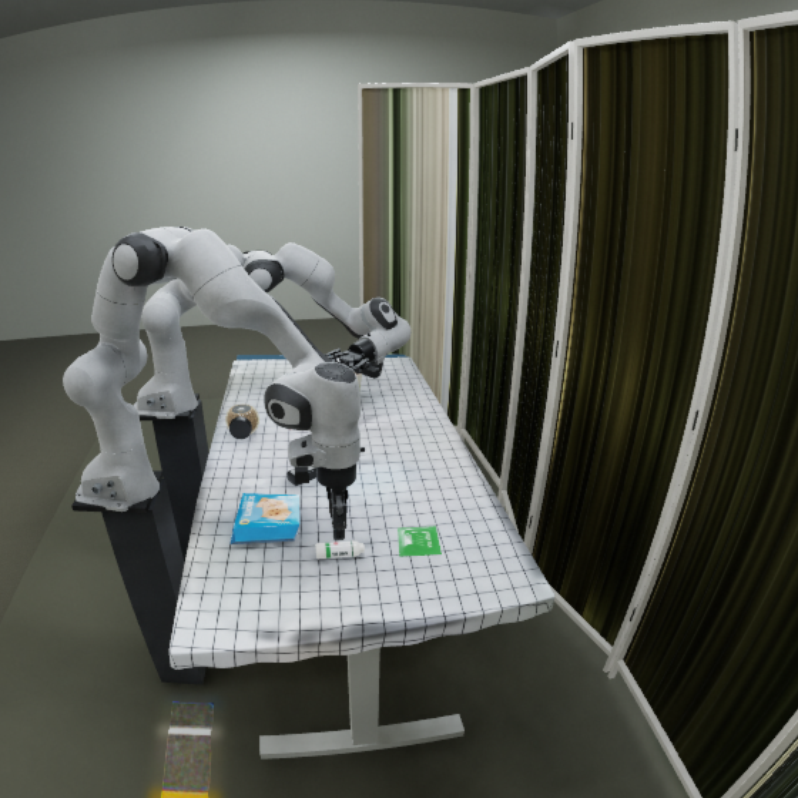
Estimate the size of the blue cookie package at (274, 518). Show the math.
Actual size: about 13.7 cm
Endpoints: (236, 518), (298, 518)
Size in the image = 298 - 236 = 62 px
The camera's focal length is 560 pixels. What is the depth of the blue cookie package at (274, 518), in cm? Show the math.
Depth = focal length * actual size / size in the image = 560 * 13.7 / 62 = 123.7 cm
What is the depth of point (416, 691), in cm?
150.4
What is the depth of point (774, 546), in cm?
88.5
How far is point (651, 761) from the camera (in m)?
1.155
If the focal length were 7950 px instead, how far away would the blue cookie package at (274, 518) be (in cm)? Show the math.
Depth = focal length * actual size / size in the image = 7950 * 13.7 / 62 = 1756.7 cm
